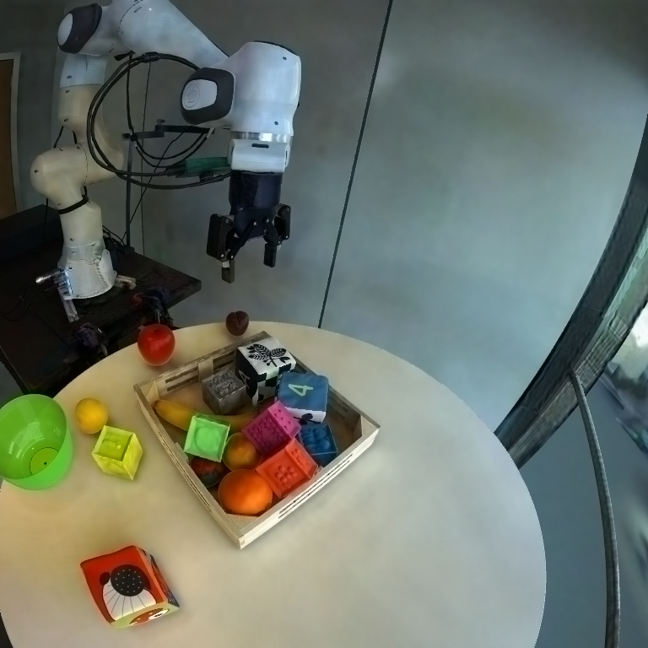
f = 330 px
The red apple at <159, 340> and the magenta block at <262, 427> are 27.1 centimeters apart.
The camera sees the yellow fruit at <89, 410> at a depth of 40.2 centimeters.
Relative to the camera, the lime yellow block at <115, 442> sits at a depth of 37.3 centimeters.
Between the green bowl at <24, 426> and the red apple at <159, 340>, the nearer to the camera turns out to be the green bowl.
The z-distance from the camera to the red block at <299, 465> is 37.5 centimeters.
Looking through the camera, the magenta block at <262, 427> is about 41.6 centimeters away.
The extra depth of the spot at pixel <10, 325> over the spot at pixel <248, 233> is 15.0 centimeters.
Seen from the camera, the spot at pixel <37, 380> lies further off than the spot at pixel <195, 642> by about 27.1 centimeters.
